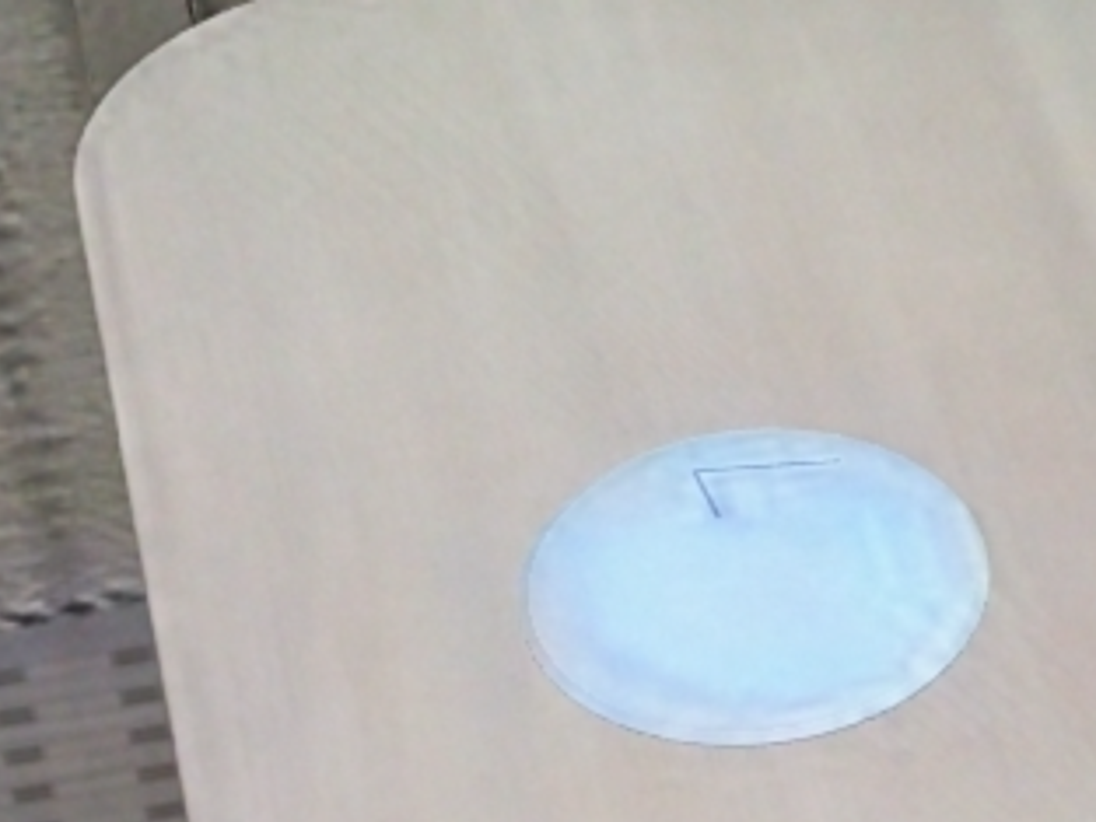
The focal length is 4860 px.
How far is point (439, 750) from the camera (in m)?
0.792
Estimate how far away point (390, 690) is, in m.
0.804
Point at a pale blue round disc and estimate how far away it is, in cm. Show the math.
Location: (726, 592)
Edges: (518, 589), (986, 589)
Size in pixels = 986 − 518 = 468 px
Physical size ≈ 7.8 cm
Depth = focal length × physical size / size in pixels = 4860 × 7.8 / 468 = 81.0 cm
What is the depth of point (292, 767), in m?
0.793
